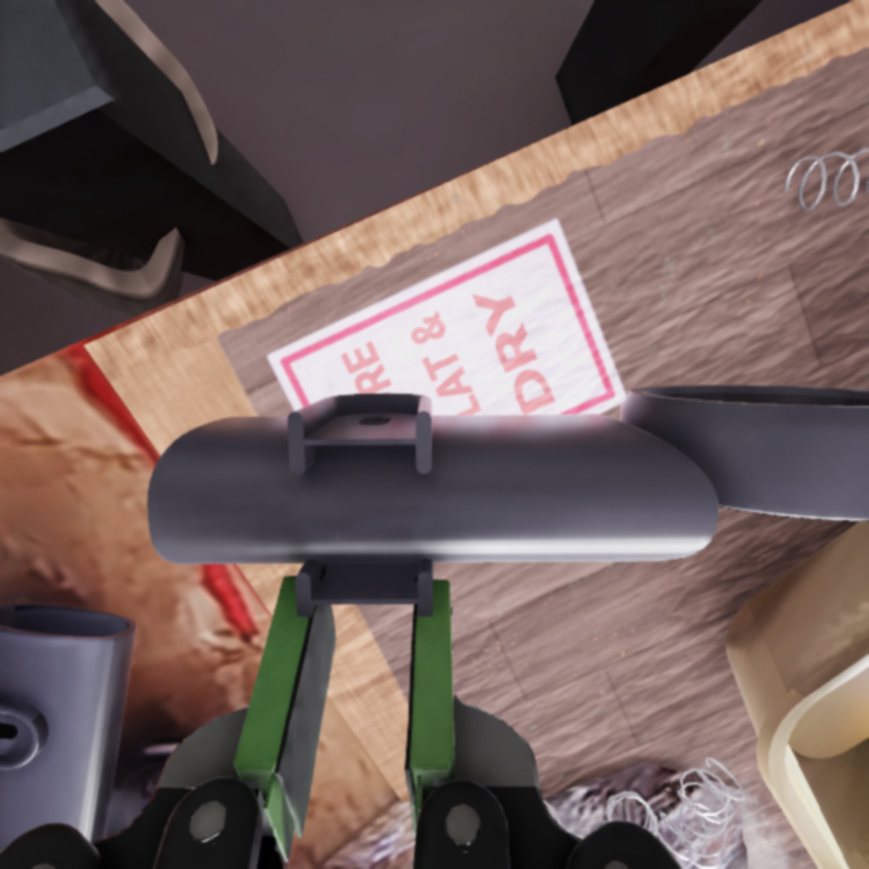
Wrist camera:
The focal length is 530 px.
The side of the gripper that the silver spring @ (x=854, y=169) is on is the right.
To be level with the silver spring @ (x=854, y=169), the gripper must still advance 0.144m.
